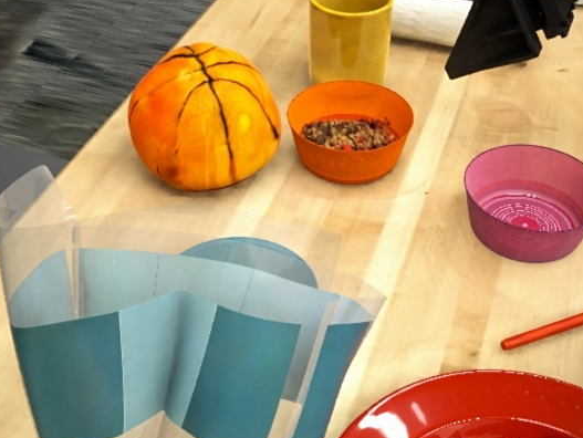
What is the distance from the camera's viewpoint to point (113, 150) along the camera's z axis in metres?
0.842

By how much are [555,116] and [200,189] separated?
38.1 cm

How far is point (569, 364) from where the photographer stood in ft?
2.100

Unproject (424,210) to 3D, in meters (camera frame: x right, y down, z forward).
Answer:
(0.119, -0.007, 0.775)

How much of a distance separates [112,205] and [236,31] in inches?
13.19

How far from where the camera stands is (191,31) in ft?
3.353

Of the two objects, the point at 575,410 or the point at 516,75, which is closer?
the point at 575,410

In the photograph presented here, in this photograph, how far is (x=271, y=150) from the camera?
0.782 m

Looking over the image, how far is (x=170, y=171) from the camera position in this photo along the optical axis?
2.488 ft

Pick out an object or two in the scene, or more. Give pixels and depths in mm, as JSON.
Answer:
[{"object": "orange pumpkin", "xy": [185, 104], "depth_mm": 730}, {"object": "clear plastic bag", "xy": [188, 417], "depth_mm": 379}, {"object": "yellow mug", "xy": [357, 54], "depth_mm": 873}, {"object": "pink plastic bowl", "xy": [507, 190], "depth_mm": 788}, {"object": "orange plastic bowl", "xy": [360, 105], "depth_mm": 859}]

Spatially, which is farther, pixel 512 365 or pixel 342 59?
pixel 342 59

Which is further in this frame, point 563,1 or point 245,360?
point 563,1

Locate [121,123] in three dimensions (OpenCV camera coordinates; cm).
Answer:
(-17.2, -9.7, 87.7)

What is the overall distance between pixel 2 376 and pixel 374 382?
10.65 inches

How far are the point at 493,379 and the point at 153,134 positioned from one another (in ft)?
1.156

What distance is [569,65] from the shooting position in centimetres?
96.7

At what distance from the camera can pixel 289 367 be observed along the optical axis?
37.7cm

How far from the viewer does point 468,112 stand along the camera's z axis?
2.938ft
